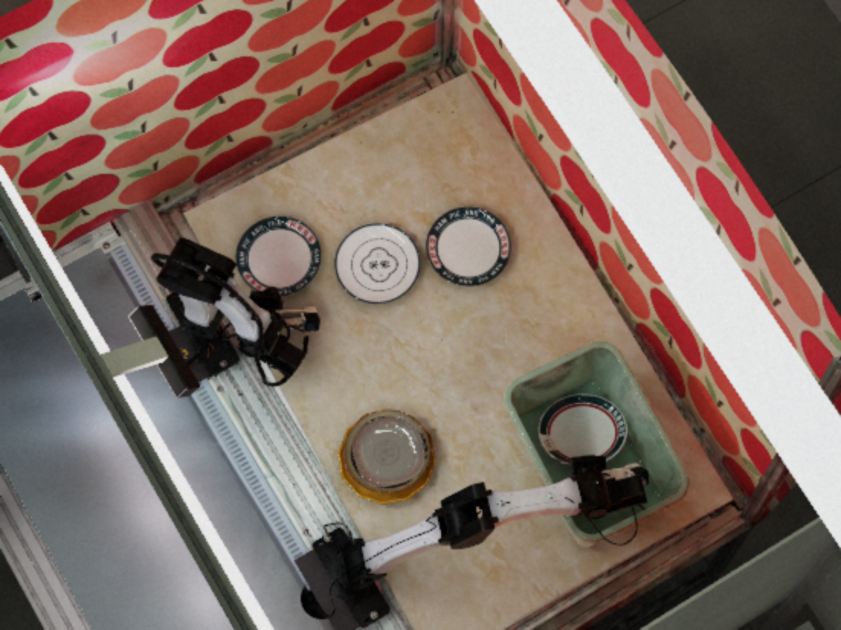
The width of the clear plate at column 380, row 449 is 0.14 m.
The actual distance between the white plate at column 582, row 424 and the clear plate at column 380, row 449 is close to 0.41 m.
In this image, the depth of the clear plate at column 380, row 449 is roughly 4.24 m.
